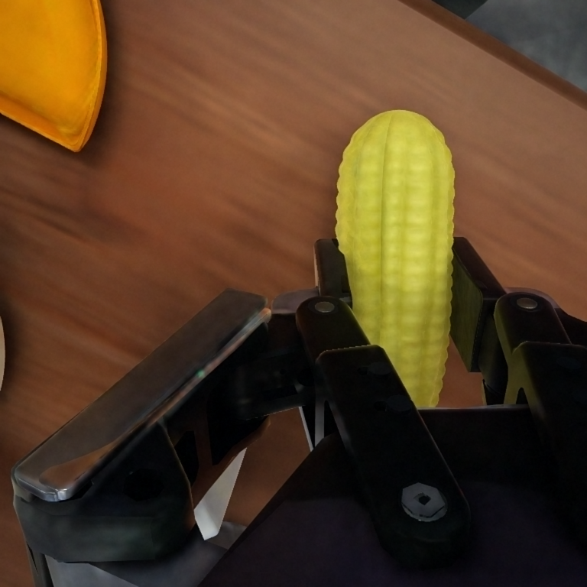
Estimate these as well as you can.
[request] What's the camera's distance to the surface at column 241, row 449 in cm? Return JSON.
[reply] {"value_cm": 12.4}
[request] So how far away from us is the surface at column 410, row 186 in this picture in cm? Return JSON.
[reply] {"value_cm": 14.3}
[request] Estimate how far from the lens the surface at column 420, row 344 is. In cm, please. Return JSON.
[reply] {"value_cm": 15.3}
